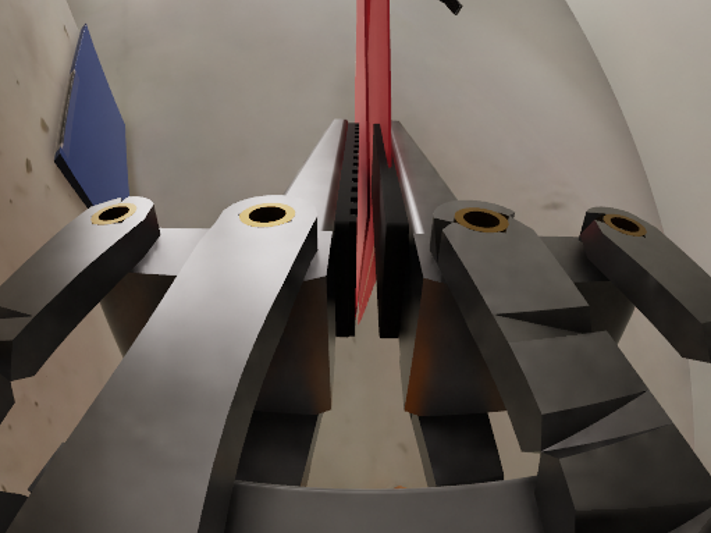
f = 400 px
What distance separates the spot at pixel (337, 89) from the blue folder seen at (86, 155)? Answer: ~51.8 cm
What distance separates the spot at pixel (304, 336) from the spot at pixel (395, 493)? Answer: ~2.4 cm
What distance separates the spot at pixel (665, 59) from the spot at pixel (539, 173)? Answer: ~45.9 cm
